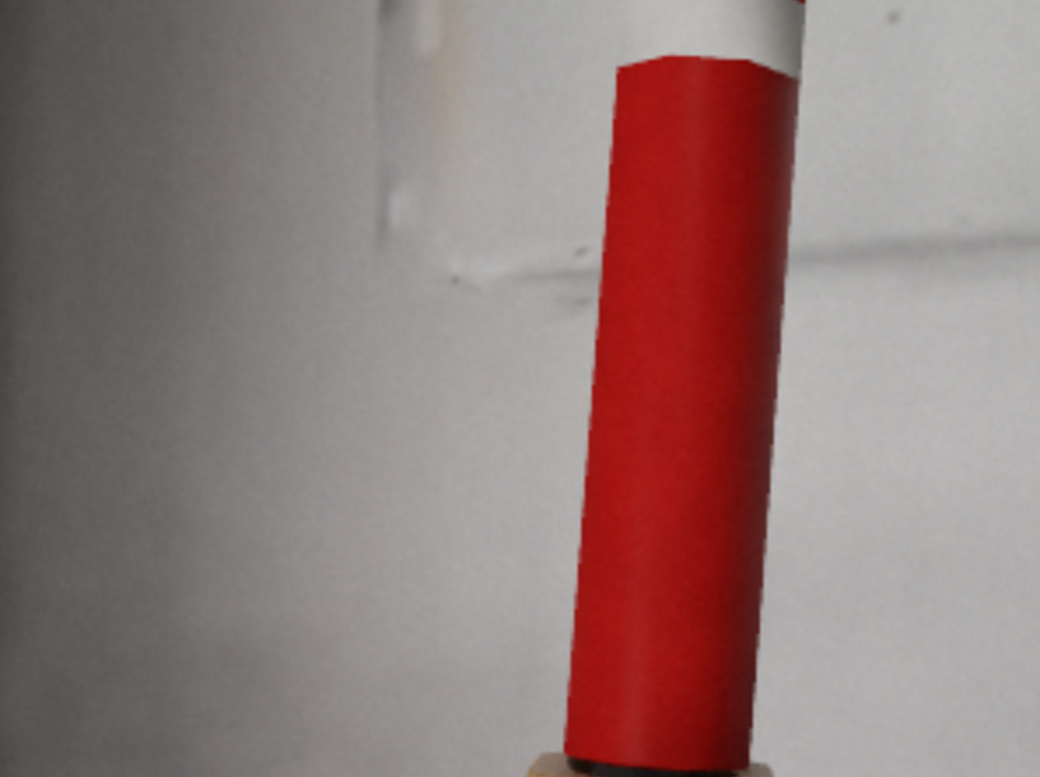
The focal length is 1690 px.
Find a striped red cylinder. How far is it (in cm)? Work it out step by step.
Position in the image: (681, 642)
Edge pixels: (599, 301), (784, 315)
Size in pixels = sqrt((784 - 599)**2 + (315 - 301)**2) = 186 px
True size ~ 1.2 cm
Distance from the camera = focal length * true size / size in pixels = 1690 * 1.2 / 186 = 10.9 cm
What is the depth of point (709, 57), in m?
0.107
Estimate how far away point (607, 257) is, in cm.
10.9
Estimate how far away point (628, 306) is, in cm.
10.8
